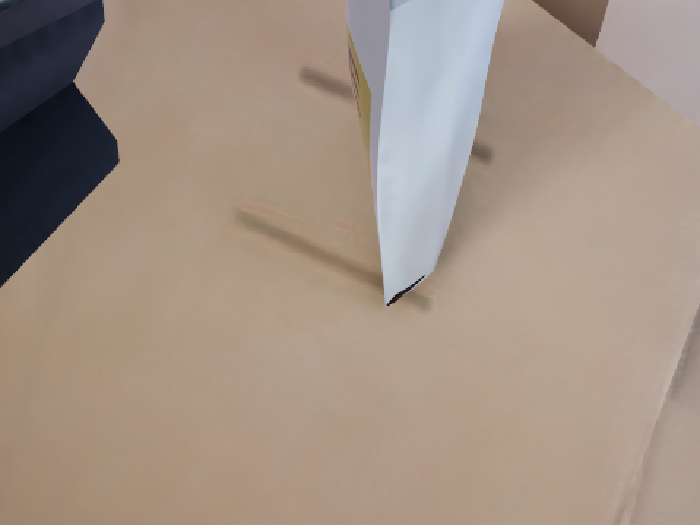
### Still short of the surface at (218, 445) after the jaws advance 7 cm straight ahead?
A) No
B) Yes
B

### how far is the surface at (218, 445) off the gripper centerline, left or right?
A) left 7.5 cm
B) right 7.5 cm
A

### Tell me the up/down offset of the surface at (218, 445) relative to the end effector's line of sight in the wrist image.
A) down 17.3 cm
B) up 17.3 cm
A

